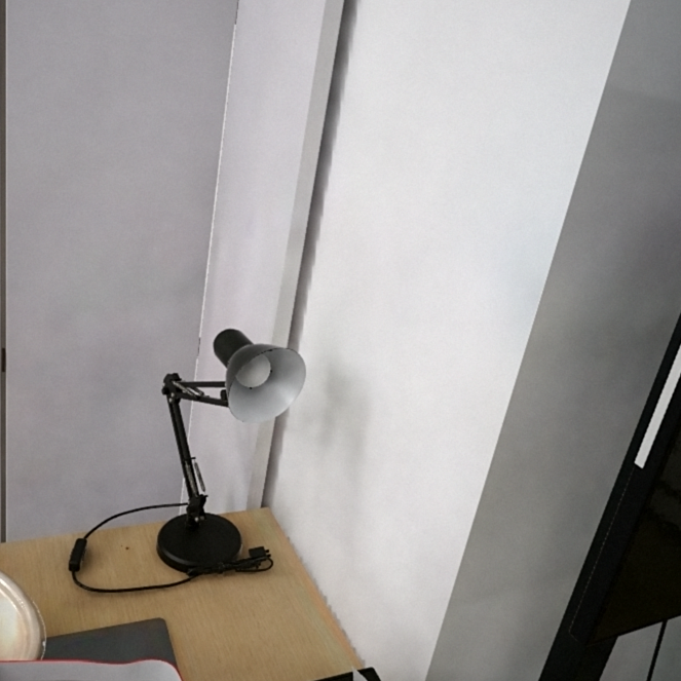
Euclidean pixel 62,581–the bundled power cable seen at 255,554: 12.0 in
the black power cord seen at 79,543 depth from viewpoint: 43.9 in
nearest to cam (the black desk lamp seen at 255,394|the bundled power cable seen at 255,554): the black desk lamp
